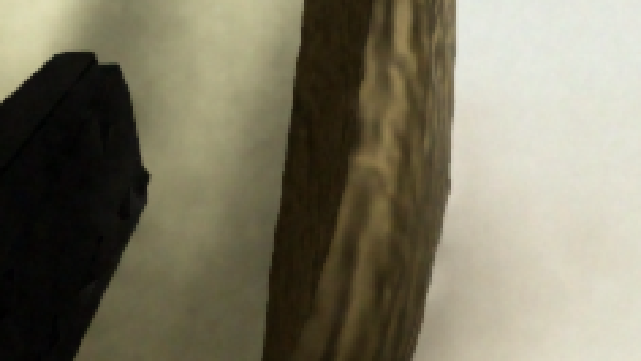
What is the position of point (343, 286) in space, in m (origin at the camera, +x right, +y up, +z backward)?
(0.002, -0.009, -0.067)

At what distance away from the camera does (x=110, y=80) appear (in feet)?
0.22

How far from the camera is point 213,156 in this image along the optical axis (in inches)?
4.67

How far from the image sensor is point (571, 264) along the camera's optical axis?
0.15 m

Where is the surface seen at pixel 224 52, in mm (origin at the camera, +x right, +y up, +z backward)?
(-15, 20, -122)

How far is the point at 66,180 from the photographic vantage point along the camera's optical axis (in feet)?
0.18

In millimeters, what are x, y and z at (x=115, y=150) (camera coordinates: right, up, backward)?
(-17, 3, -67)

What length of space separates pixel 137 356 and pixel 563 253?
0.284ft

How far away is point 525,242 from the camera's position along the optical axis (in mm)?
152

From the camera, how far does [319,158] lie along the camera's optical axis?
0.11 metres

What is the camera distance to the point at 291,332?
4.15 inches

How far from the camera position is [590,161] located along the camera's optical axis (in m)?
0.16

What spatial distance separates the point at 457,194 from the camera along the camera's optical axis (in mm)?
152
